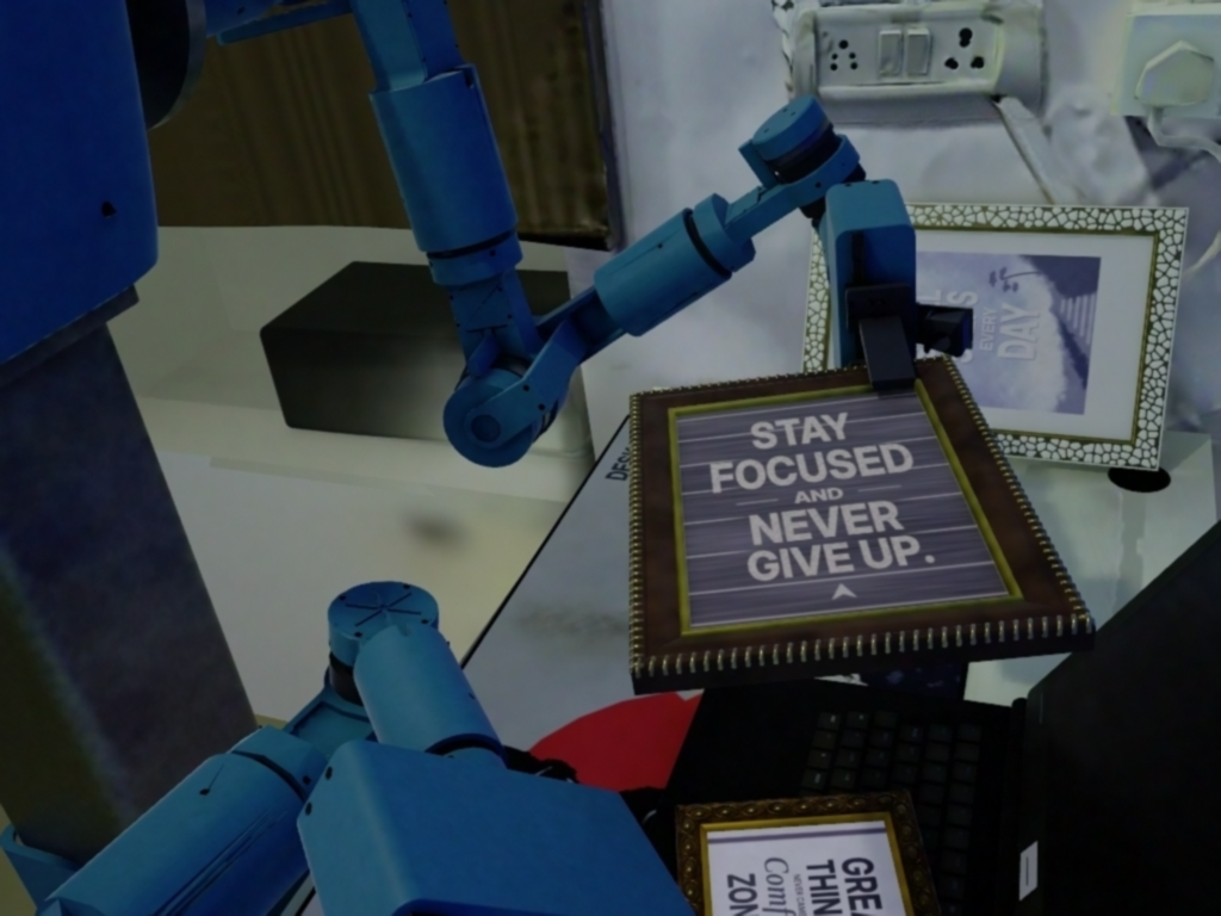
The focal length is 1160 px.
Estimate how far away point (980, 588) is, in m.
0.492
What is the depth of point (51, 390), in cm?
61.0
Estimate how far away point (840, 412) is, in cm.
63.7
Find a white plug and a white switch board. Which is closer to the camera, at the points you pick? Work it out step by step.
White plug: pixel (1170, 87), depth: about 94.6 cm
White switch board: pixel (921, 74), depth: about 107.3 cm
Depths: 94.6 < 107.3
Closer: white plug
